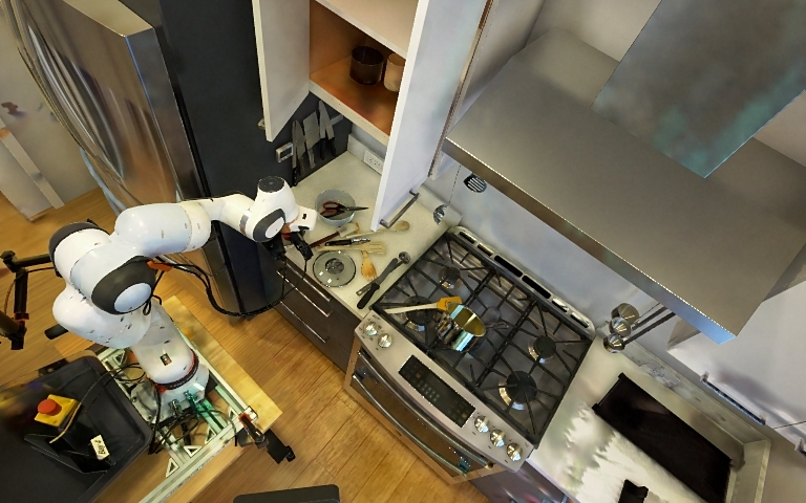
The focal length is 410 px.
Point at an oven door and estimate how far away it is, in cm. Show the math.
Location: (411, 435)
Opposite edges: (346, 374), (466, 480)
Size in the image = sqrt((466 - 346)^2 + (480 - 374)^2) = 160 px
Actual size ≈ 75.4 cm
Distance from the camera = focal length * actual size / size in the image = 410 * 75.4 / 160 = 193.2 cm
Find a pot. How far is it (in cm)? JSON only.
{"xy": [465, 323], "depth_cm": 162.4}
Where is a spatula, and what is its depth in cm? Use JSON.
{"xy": [442, 302], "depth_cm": 165.6}
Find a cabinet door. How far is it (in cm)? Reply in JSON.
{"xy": [291, 44], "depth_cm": 123.3}
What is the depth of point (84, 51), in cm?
111.2
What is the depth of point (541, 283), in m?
1.773
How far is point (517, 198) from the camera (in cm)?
98.7
